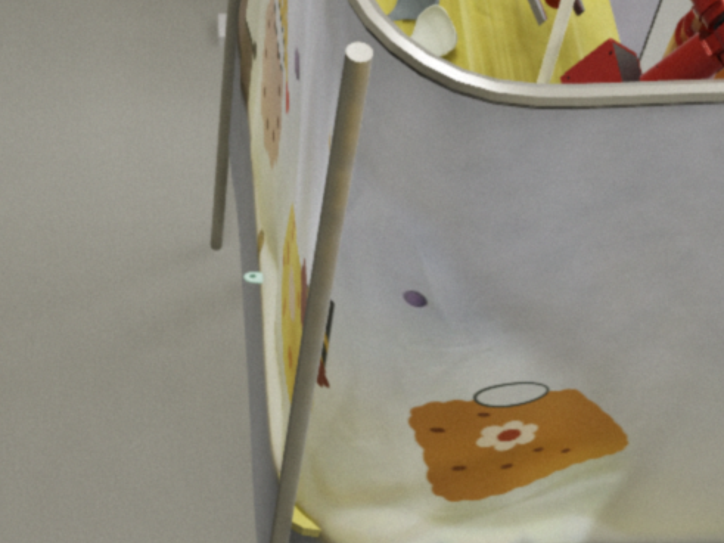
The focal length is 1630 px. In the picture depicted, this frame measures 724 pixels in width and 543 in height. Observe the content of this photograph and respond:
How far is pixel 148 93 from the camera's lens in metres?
3.50

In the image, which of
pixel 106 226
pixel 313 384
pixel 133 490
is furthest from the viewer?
pixel 106 226

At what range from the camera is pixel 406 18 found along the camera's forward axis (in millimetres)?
2658

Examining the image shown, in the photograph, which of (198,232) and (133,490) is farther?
(198,232)

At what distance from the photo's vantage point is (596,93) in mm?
1398

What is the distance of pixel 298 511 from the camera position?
6.900ft

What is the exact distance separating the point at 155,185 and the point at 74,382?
50.6 centimetres

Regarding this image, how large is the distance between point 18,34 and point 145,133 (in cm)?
39.4

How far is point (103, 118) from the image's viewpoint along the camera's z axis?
344.4 cm

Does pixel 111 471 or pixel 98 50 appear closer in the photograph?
pixel 111 471

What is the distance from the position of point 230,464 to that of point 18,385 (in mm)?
425

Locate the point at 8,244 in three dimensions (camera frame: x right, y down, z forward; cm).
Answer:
(-70.0, -5.4, 321.9)

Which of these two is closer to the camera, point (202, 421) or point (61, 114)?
point (202, 421)

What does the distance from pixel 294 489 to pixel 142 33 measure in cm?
185.8

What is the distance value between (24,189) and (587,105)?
6.886 feet

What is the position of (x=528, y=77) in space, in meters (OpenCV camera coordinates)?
(0.269, -0.313, 2.624)

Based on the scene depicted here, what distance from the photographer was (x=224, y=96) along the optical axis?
2.91 m

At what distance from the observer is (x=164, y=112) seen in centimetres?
347.4

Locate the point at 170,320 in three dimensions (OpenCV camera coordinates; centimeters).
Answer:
(-37.2, 9.6, 315.4)

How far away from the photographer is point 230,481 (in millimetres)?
2958

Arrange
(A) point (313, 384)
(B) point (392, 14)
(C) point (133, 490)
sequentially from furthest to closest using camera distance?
(C) point (133, 490), (B) point (392, 14), (A) point (313, 384)

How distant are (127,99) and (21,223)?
400 millimetres

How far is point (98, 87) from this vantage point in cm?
349.5
